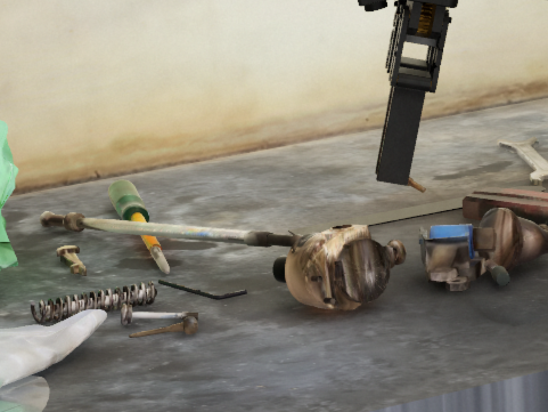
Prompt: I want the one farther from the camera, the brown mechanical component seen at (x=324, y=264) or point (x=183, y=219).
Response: Point (x=183, y=219)

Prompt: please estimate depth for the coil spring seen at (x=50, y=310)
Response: 7.4 feet

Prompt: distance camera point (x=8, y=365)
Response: 6.8 feet

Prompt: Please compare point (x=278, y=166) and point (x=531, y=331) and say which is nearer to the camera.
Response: Point (x=531, y=331)

